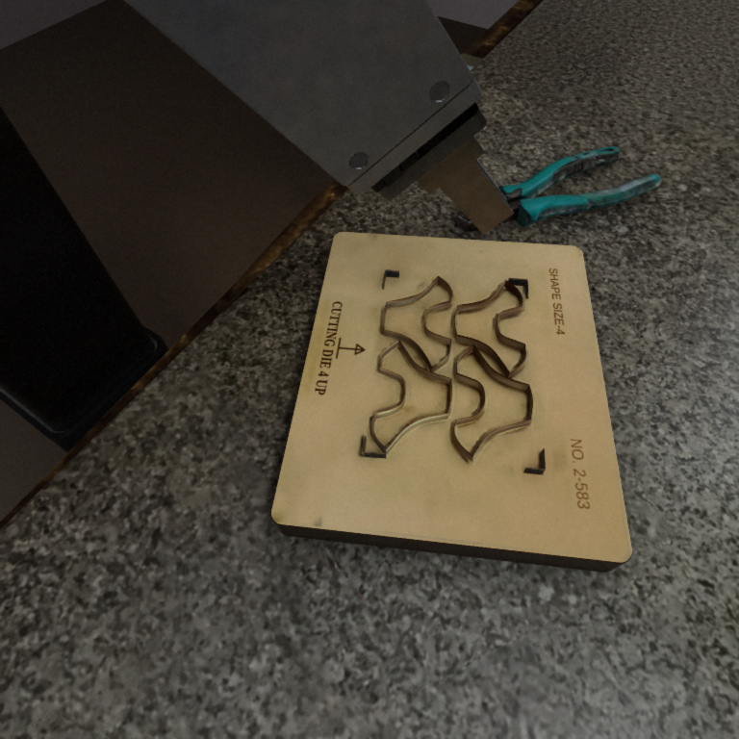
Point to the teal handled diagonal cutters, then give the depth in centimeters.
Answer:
[524,202], 37.4 centimeters

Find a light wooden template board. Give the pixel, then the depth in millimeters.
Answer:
(491,414), 269 millimeters

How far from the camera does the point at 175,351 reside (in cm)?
36.1

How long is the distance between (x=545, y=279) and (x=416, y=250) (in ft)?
0.28

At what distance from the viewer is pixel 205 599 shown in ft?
0.79

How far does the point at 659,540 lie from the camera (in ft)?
0.82

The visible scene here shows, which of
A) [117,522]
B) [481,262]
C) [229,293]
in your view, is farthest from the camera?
[229,293]

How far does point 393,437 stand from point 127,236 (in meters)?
1.84

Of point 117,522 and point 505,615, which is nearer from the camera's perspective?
point 505,615

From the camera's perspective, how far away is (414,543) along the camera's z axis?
23.8 cm

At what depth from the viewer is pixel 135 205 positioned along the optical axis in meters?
1.89

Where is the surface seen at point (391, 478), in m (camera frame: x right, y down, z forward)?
(0.011, 0.055, 0.251)

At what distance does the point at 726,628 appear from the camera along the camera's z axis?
22.8 cm

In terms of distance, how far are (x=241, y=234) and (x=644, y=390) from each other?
1685 mm

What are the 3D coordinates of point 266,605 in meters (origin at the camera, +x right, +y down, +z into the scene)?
(-0.049, 0.113, 0.238)

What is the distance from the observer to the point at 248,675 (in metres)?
0.22

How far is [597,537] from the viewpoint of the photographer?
0.763 feet

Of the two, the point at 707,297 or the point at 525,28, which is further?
the point at 525,28

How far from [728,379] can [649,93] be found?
32.7 centimetres
